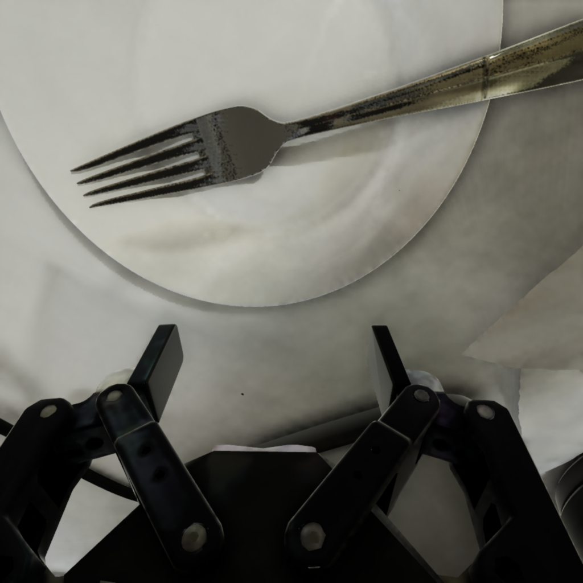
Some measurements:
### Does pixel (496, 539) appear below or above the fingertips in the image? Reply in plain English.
Pixel (496, 539) appears below the fingertips in the image.

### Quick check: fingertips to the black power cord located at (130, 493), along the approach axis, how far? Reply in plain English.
About 8 millimeters.

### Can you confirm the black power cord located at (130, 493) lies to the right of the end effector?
No.

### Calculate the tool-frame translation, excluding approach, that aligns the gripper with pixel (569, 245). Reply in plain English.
Go 147 millimeters to the right and 30 millimeters up.

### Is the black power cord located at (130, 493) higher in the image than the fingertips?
No.

